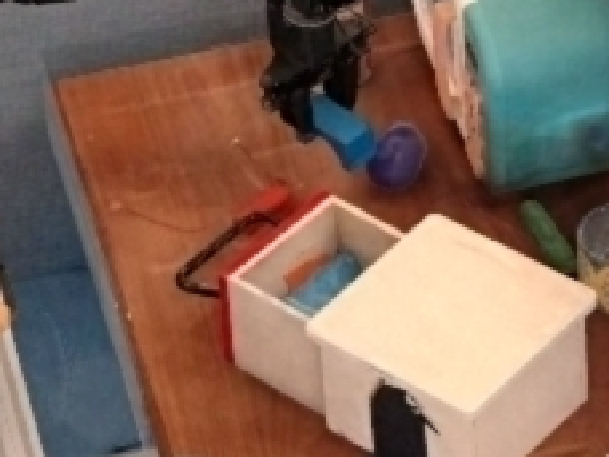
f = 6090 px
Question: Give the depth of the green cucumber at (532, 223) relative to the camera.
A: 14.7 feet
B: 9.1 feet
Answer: A: 14.7 feet

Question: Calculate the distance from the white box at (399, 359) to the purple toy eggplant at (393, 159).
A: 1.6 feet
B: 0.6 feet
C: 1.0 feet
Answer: C: 1.0 feet

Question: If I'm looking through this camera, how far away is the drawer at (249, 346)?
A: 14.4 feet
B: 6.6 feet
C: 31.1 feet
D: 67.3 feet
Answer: A: 14.4 feet

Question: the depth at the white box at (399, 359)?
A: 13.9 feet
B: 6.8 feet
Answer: A: 13.9 feet

